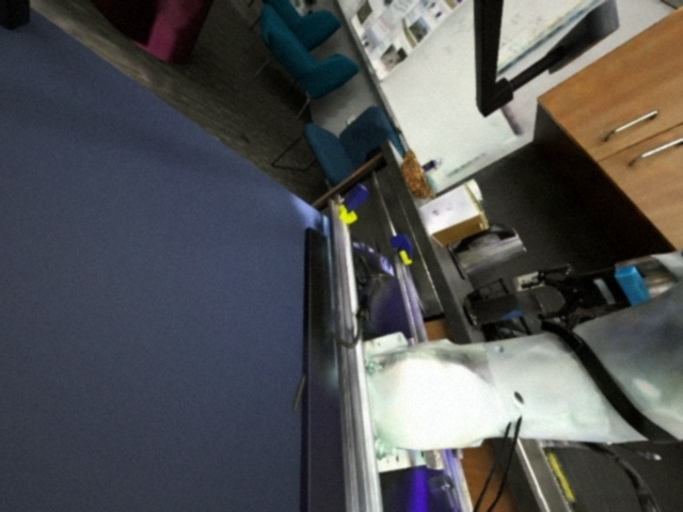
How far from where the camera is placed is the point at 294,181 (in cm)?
176.2

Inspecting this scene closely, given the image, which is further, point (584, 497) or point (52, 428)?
point (584, 497)

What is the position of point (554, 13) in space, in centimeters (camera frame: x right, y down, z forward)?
(123.5, -140.8, 121.6)

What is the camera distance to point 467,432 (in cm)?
24.8

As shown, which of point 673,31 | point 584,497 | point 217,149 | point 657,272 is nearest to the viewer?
point 217,149

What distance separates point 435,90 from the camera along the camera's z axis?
159.9 cm

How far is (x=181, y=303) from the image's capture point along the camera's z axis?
168 mm

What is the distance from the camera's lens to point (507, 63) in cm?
132.1

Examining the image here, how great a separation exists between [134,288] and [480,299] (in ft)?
2.808

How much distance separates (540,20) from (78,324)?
2.275 m

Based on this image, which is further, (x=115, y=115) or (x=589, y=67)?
(x=589, y=67)

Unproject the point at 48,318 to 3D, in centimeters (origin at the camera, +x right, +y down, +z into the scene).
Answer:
(-16.4, 3.5, 11.7)

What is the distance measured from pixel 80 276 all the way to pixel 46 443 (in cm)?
8.6

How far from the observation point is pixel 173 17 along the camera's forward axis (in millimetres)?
1076

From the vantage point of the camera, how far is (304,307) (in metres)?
0.263

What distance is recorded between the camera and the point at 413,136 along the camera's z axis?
164.5 centimetres

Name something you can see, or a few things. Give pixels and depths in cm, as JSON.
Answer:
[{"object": "wooden cabinet", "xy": [630, 78], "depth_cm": 67.1}, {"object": "box", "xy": [447, 210], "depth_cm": 67.6}, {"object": "blue chair", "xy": [360, 133], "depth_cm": 161.9}]

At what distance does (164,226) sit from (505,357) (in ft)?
1.300
